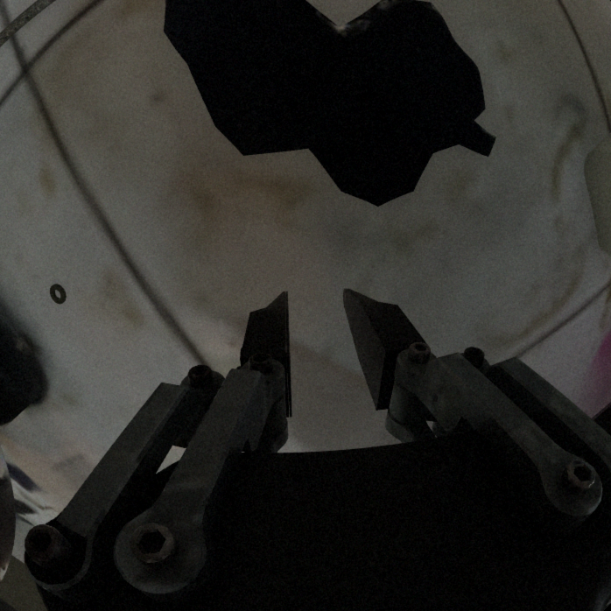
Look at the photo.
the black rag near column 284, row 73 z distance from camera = 5.6 inches
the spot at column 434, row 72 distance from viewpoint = 5.7 inches
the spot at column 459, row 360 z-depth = 2.2 inches
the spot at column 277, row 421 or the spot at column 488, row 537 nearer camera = the spot at column 488, row 537
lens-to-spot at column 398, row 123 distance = 6.3 inches
